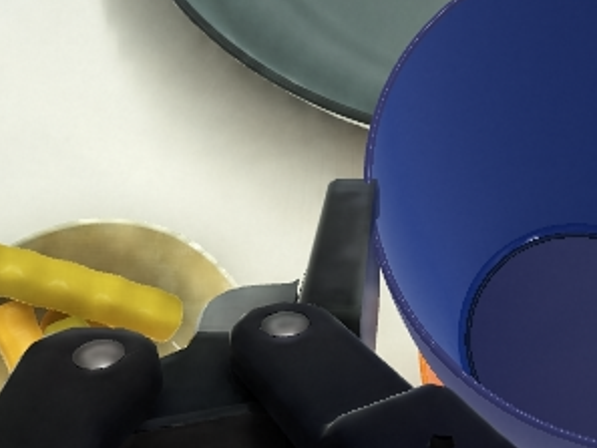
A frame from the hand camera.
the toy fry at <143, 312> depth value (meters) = 0.30
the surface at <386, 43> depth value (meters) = 0.35
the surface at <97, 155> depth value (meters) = 0.35
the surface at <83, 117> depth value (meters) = 0.35
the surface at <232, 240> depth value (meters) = 0.33
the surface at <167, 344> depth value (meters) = 0.32
